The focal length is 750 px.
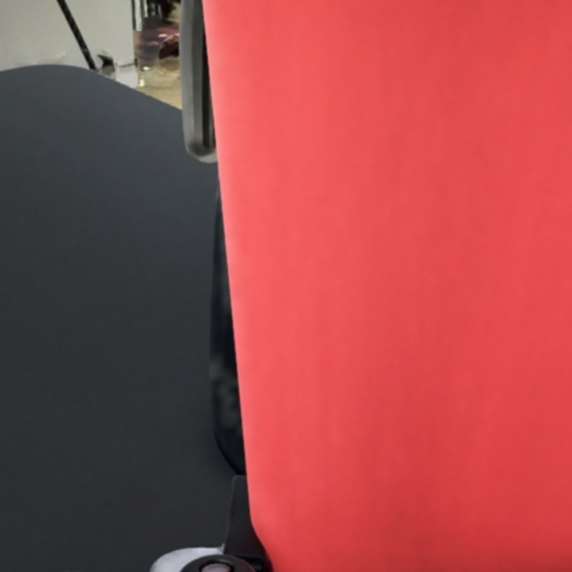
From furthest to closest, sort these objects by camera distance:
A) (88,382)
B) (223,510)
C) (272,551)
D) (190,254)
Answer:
(190,254) → (88,382) → (223,510) → (272,551)

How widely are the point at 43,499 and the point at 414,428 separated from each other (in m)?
0.23

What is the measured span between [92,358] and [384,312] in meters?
0.28

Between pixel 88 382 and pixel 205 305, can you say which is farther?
pixel 205 305

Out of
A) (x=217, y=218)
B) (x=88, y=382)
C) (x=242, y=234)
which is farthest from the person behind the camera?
(x=88, y=382)

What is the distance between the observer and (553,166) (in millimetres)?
71

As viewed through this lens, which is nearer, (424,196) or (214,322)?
(424,196)

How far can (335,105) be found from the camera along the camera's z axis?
0.254ft

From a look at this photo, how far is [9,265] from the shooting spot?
410mm

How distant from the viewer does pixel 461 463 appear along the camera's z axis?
0.298 feet

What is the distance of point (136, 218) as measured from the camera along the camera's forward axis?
46.3cm

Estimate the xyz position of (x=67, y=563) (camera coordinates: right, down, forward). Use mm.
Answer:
(-76, 96, 258)

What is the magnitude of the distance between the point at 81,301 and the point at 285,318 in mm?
309

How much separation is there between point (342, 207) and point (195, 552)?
0.247 feet

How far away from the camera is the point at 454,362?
84 millimetres

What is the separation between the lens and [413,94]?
7.2 centimetres

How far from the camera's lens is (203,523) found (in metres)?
0.28

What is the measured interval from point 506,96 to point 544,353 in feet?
0.10

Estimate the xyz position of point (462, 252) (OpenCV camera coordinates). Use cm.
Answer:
(1.8, -0.3, 7.8)

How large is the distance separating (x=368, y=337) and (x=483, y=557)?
3.5 centimetres

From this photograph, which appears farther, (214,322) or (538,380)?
(214,322)

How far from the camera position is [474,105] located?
70mm

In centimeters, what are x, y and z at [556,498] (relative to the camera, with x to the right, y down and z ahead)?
(3.4, 2.6, 9.3)
